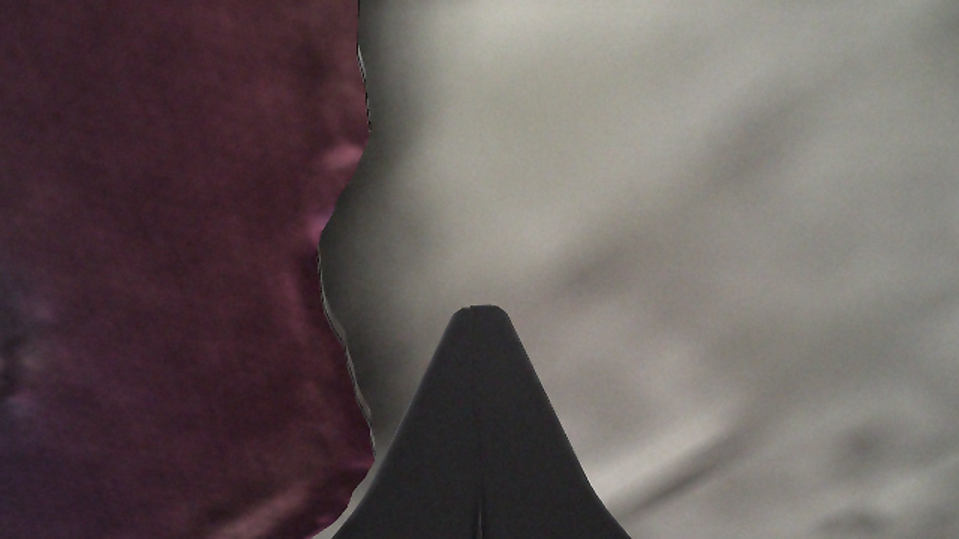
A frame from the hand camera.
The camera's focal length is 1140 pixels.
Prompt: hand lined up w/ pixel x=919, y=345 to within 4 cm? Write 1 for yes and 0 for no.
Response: 0

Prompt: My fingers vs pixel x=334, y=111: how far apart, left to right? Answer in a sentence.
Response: To line the gripper up with pixel x=334, y=111, it needs to move 1.3 cm to the left.

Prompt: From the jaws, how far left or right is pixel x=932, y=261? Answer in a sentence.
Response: Measured left/right from the fingertips, pixel x=932, y=261 sits 5.6 cm to the right.

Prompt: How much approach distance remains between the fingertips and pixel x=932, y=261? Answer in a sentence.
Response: Along where the gripper points, the separation between its tips and pixel x=932, y=261 is 2.8 cm.

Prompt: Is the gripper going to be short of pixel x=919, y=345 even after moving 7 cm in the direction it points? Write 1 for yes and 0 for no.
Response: 0

